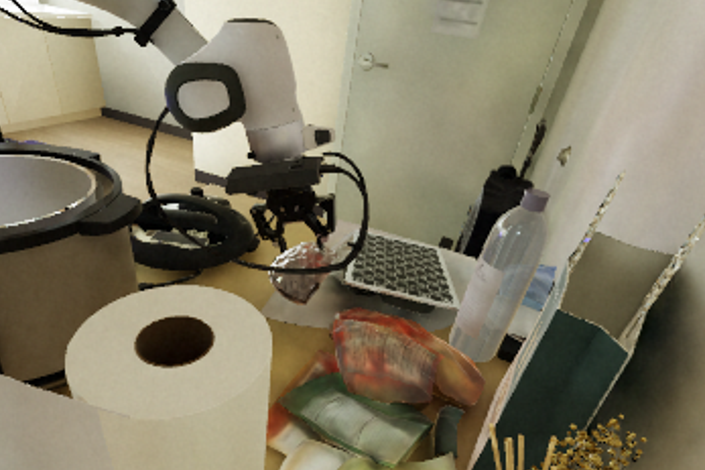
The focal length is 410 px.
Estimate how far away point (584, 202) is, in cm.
90.0
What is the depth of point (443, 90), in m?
2.063
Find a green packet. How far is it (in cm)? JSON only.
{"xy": [362, 428], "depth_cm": 47.6}
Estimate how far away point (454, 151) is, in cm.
218.4
